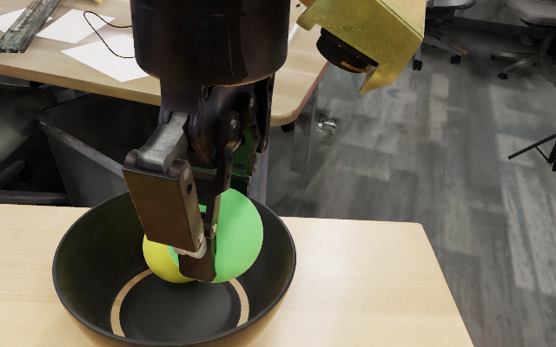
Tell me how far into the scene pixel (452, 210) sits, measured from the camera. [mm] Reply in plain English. Somewhere near 2056 millimeters.
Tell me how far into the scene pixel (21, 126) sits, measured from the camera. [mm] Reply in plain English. Somewhere near 1430 millimeters.
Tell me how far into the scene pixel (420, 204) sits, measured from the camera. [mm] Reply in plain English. Somewhere near 2075 millimeters.
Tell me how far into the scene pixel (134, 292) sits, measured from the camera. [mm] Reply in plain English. Somewhere near 400 millimeters.
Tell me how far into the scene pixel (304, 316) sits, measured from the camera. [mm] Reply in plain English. Somewhere near 397 millimeters.
